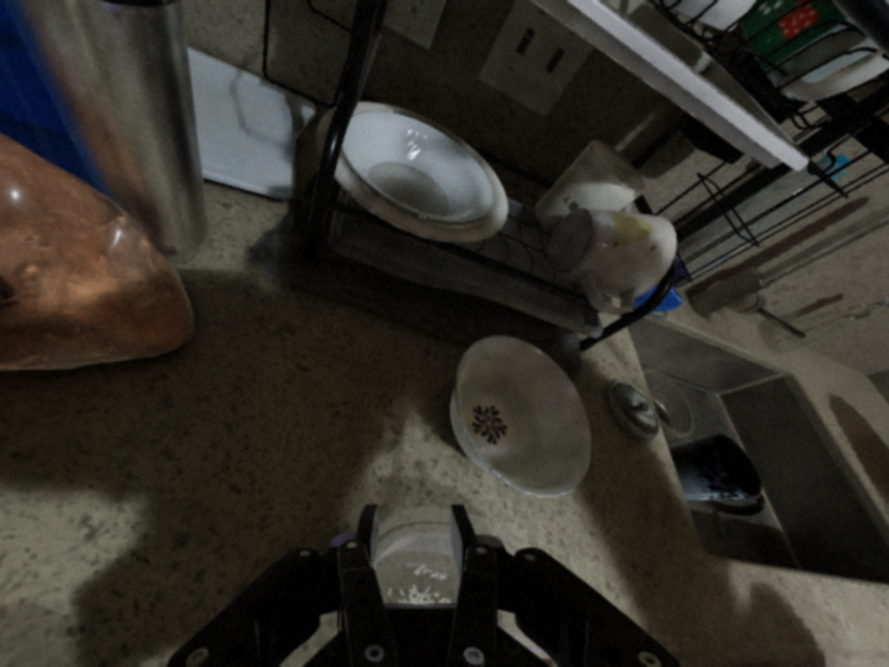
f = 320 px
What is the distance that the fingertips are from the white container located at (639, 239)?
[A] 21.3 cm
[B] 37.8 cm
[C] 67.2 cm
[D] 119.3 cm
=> [B] 37.8 cm
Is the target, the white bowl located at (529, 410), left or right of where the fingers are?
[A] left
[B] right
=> [B] right
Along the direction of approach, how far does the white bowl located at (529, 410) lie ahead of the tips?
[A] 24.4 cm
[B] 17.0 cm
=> [B] 17.0 cm
